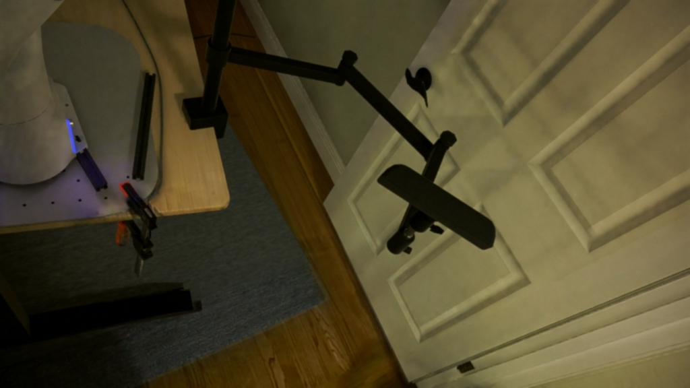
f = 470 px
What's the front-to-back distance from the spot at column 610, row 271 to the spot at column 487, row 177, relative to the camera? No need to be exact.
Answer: 23 cm
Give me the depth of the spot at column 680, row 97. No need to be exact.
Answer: 82 cm
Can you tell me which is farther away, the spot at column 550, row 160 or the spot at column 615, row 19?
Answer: the spot at column 550, row 160
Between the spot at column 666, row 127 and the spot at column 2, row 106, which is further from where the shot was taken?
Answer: the spot at column 666, row 127
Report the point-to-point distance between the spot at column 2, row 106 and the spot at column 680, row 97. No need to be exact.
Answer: 107 cm
